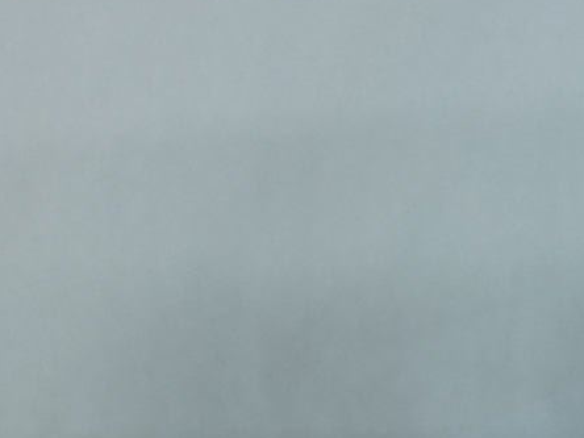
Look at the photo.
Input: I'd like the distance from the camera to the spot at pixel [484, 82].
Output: 0.172 metres
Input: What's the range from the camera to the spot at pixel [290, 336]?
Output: 0.170 metres
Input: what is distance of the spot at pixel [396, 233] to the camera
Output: 0.170 metres
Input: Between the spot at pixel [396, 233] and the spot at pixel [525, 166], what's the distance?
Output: 0.024 metres
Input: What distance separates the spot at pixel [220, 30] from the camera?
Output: 0.184 metres
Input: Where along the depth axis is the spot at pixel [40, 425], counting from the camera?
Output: 0.176 metres
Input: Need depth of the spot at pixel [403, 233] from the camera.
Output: 0.170 metres
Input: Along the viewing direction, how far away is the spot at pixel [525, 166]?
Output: 0.168 metres
